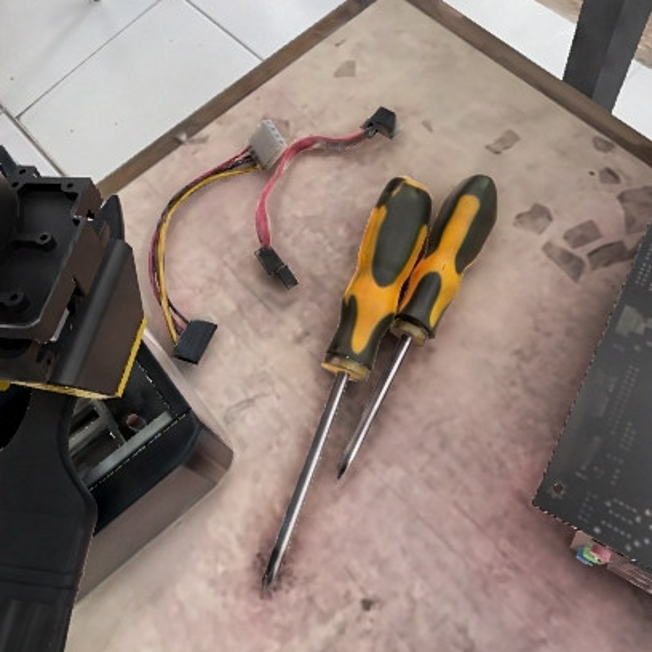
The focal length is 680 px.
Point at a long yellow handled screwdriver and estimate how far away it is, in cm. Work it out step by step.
Position in the image: (350, 358)
Opposite edges: (262, 588), (414, 180)
Apparent size = √((414 - 262)² + (588 - 180)²) = 435 px
Physical size ≈ 20.6 cm
Depth = focal length · physical size / apparent size = 680 · 20.6 / 435 = 32.2 cm
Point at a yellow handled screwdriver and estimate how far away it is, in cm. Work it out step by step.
Position in the image: (462, 221)
Opposite edges: (337, 476), (487, 176)
Apparent size = √((487 - 337)² + (476 - 176)²) = 335 px
Physical size ≈ 16.9 cm
Depth = focal length · physical size / apparent size = 680 · 16.9 / 335 = 34.3 cm
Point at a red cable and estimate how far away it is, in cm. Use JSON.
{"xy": [269, 262], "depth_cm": 36.2}
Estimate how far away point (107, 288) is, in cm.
24.3
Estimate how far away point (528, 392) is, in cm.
32.9
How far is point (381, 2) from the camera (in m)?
0.464
